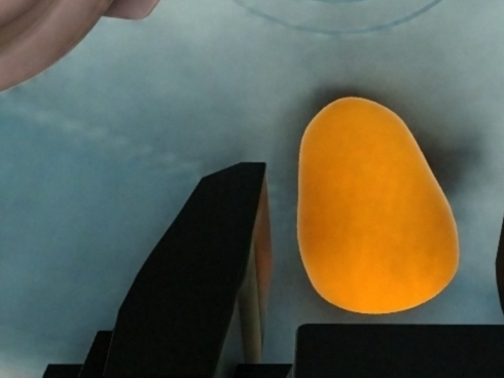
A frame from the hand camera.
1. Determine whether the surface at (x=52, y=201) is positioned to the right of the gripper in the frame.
no
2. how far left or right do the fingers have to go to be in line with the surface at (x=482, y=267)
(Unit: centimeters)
right by 2.9cm
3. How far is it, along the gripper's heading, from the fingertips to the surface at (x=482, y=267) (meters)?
~0.026m
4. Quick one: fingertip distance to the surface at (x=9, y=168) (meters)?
~0.075m
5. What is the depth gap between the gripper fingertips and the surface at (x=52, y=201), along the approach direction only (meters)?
~0.006m
